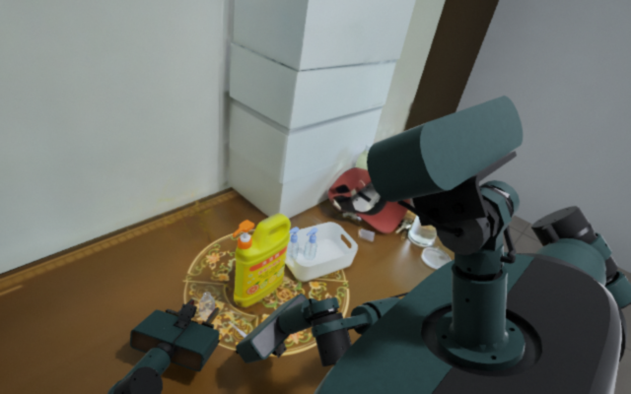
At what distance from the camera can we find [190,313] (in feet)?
2.48

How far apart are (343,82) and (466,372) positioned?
942mm

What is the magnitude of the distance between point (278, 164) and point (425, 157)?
2.987 feet

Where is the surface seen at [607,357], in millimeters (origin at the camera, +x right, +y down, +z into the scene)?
(218, 119, 273)

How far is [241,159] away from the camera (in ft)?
4.03

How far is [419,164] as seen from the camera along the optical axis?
8.13 inches

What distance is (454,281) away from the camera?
11.34 inches

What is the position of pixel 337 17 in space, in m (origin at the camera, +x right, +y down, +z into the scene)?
(0.056, -0.457, 0.931)

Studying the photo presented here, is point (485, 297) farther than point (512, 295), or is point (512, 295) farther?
point (512, 295)

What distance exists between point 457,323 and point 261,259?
594 millimetres

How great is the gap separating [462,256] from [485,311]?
0.149ft

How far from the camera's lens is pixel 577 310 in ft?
1.04

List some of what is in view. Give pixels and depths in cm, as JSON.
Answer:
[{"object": "yellow jug", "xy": [268, 258], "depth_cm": 86.1}, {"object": "white carton", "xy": [356, 89], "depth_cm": 115.4}]

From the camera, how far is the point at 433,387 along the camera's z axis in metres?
0.26

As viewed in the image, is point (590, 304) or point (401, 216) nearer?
point (590, 304)

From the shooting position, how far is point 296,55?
91.2cm

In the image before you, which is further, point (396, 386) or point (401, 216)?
point (401, 216)

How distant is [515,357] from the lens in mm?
277
